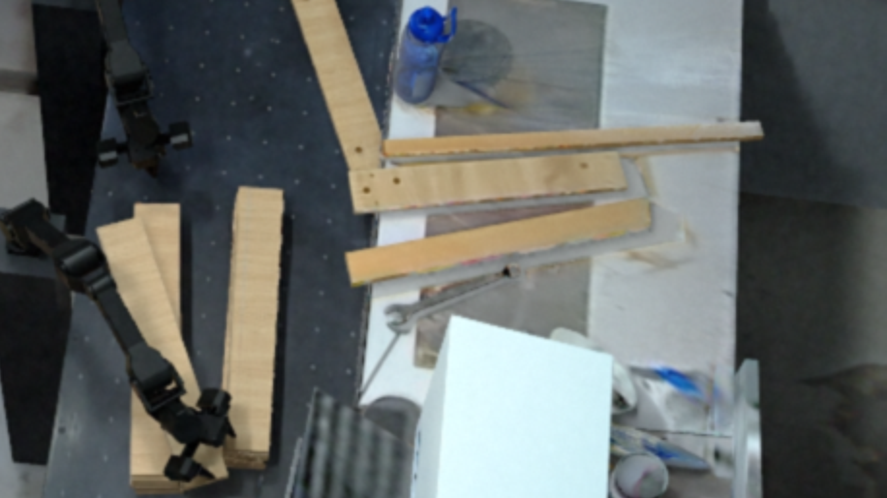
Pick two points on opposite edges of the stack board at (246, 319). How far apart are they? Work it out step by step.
True size ≈ 9.1 cm
Endpoints: (230, 319), (276, 321)
Size in pixels = sqrt((276 - 230)^2 + (321 - 319)^2) = 46 px
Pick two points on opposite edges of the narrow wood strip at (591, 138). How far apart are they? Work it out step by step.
True size ≈ 79.5 cm
Endpoints: (381, 149), (762, 130)
Size in pixels = sqrt((762 - 381)^2 + (149 - 130)^2) = 381 px
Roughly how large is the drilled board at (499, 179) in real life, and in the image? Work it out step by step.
True size ≈ 55.8 cm
Endpoints: (350, 192), (621, 170)
Size in pixels = sqrt((621 - 350)^2 + (192 - 170)^2) = 272 px
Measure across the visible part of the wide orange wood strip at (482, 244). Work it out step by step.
True size ≈ 63.2 cm
Endpoints: (346, 270), (650, 213)
Size in pixels = sqrt((650 - 346)^2 + (270 - 213)^2) = 309 px
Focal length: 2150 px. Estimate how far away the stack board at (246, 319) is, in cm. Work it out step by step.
Depth = focal length * true size / size in pixels = 2150 * 9.1 / 46 = 425.3 cm
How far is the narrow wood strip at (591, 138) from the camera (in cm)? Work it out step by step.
Depth = focal length * true size / size in pixels = 2150 * 79.5 / 381 = 448.6 cm
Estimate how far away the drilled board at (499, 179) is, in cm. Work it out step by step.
Depth = focal length * true size / size in pixels = 2150 * 55.8 / 272 = 441.1 cm
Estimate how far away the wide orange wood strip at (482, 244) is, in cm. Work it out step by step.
Depth = focal length * true size / size in pixels = 2150 * 63.2 / 309 = 439.7 cm
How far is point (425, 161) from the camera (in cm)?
436.5
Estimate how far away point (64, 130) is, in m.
4.901
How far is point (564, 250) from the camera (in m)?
4.311
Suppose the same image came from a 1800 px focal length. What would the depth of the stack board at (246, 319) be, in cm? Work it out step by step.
Depth = focal length * true size / size in pixels = 1800 * 9.1 / 46 = 356.1 cm
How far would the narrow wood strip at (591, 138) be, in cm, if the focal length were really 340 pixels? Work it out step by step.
Depth = focal length * true size / size in pixels = 340 * 79.5 / 381 = 70.9 cm
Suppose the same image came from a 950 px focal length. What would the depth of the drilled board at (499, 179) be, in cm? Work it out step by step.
Depth = focal length * true size / size in pixels = 950 * 55.8 / 272 = 194.9 cm
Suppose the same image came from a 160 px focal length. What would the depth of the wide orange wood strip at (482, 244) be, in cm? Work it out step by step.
Depth = focal length * true size / size in pixels = 160 * 63.2 / 309 = 32.7 cm
